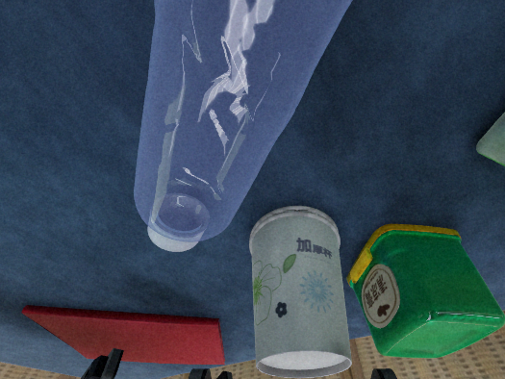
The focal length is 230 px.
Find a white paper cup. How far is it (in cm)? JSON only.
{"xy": [319, 341], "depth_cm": 11.1}
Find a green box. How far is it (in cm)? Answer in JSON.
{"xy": [446, 307], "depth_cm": 13.5}
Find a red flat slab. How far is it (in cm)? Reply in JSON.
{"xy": [163, 341], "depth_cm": 33.2}
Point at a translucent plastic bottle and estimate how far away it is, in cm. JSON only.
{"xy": [199, 157], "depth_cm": 8.0}
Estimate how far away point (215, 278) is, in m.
0.23
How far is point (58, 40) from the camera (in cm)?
10.1
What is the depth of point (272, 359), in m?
0.13
